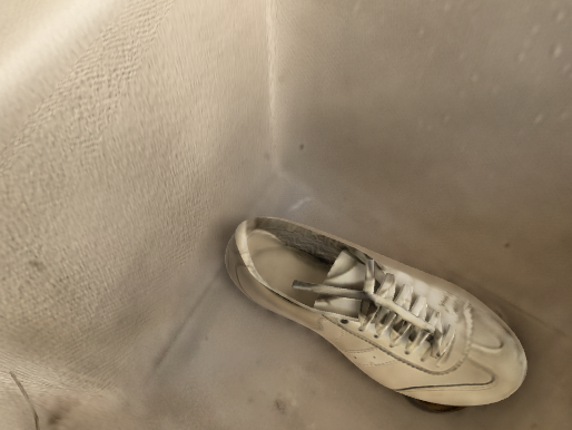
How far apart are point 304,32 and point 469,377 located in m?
0.266

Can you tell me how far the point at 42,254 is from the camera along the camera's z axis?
246 millimetres

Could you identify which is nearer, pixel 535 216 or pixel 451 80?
pixel 451 80

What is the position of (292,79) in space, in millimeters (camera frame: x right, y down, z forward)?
(4, -94, 372)

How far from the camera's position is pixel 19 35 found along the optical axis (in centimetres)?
19.3

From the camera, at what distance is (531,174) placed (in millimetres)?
324

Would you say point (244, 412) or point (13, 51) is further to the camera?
point (244, 412)

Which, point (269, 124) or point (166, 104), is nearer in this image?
point (166, 104)

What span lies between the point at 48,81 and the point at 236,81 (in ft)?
0.488

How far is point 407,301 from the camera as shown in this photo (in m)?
0.366

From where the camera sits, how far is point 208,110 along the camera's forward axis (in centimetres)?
32.5

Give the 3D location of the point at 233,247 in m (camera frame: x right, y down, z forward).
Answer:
(-0.039, 0.024, 0.390)

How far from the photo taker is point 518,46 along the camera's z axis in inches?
10.12

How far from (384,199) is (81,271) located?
24.6 cm

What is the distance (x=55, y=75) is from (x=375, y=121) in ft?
0.706

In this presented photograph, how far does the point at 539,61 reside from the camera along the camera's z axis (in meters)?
0.258

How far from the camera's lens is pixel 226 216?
440 millimetres
